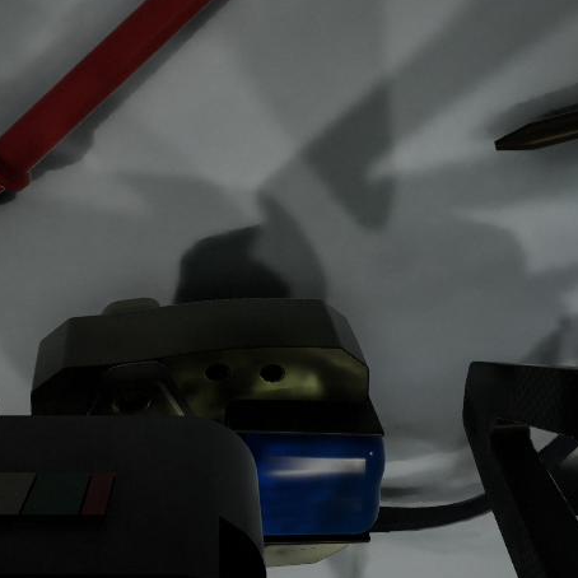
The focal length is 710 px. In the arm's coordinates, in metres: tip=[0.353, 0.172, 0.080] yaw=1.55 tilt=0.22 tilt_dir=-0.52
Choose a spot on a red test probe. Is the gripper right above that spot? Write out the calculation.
Red test probe: pixel (126, 47)
Going straight down, the gripper lands at: (231, 378)
Error right in the picture ≈ -0.023 m
Error up in the picture ≈ 0.061 m
Picture right, in the arm's axes = (cos(yaw), sin(yaw)) = (cos(1.55), sin(1.55)) = (0.021, 1.000)
Picture up, in the arm's axes = (-sin(yaw), cos(yaw)) = (-1.000, 0.021)
Move = error right * picture right + error up * picture up = -0.023 * (0.021, 1.000) + 0.061 * (-1.000, 0.021) = (-0.061, -0.022) m
Target = tip + move = (0.353, 0.172) + (-0.061, -0.022) = (0.292, 0.150) m
Length of the move = sqrt((-0.061)^2 + (-0.022)^2) = 0.065 m
Lined up (within 0.02 m)? 0.065 >= 0.02, so no
